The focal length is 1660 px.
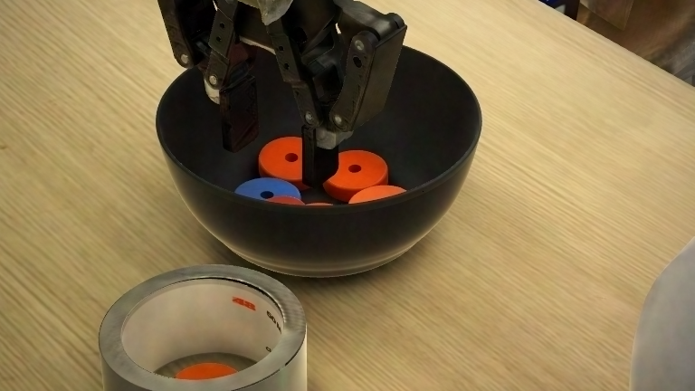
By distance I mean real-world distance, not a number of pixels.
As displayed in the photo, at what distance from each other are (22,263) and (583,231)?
0.987 ft

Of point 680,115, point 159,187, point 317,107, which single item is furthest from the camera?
point 680,115

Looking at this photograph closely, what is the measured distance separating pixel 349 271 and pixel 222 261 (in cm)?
7.1

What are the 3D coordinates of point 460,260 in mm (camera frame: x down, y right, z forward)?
(34, 60, 881)

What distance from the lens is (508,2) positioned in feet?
3.65

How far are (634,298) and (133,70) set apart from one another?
1.187 ft

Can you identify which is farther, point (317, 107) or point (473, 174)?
point (473, 174)

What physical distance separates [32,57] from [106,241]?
0.21m

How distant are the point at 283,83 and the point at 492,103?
0.451 feet

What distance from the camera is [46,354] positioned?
818 millimetres

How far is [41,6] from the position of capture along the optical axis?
1.11m

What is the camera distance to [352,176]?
0.92 meters

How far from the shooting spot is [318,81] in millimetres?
802

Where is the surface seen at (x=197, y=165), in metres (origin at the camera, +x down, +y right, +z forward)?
(-0.017, -0.083, 0.917)

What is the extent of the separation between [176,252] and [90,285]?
51 millimetres

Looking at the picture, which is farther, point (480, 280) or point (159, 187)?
point (159, 187)

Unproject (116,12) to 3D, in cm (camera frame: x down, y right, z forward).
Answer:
(-12.1, -15.3, 110.1)

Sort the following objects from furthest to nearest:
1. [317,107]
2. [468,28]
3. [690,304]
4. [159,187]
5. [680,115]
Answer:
[468,28] → [680,115] → [159,187] → [317,107] → [690,304]

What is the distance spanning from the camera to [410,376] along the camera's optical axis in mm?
806

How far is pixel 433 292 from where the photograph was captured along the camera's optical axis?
2.816ft

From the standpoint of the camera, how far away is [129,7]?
3.629ft

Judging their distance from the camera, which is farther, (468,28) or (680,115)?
(468,28)

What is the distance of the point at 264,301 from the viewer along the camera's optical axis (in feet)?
2.58
